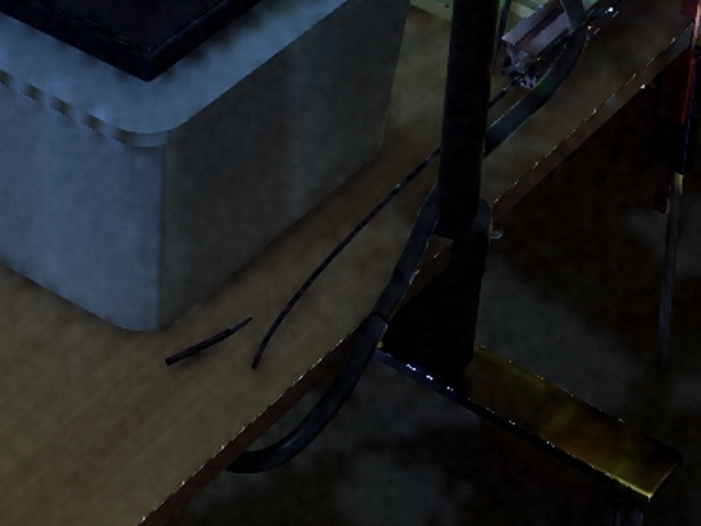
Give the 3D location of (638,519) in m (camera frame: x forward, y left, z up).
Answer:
(2.751, -0.311, -0.277)

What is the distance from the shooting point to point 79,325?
192.2 centimetres

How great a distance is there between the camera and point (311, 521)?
112.13 inches

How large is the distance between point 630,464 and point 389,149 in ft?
2.536

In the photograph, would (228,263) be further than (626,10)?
No

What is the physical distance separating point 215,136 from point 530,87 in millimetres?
431

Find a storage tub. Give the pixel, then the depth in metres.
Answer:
[117,222], 1.842 metres

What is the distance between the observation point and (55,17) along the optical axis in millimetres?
1817

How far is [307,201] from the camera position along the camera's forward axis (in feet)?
6.657

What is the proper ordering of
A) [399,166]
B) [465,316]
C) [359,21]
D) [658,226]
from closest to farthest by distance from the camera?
[359,21] → [399,166] → [465,316] → [658,226]

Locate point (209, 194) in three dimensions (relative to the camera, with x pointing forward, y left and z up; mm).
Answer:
(1874, 104, 51)

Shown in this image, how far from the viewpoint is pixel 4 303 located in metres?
1.938

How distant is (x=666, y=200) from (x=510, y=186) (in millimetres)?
370

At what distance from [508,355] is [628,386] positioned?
148mm

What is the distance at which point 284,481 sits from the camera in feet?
9.488

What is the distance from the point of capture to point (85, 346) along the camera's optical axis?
1905 mm

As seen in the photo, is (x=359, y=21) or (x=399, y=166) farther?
(x=399, y=166)

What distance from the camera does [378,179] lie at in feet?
6.816
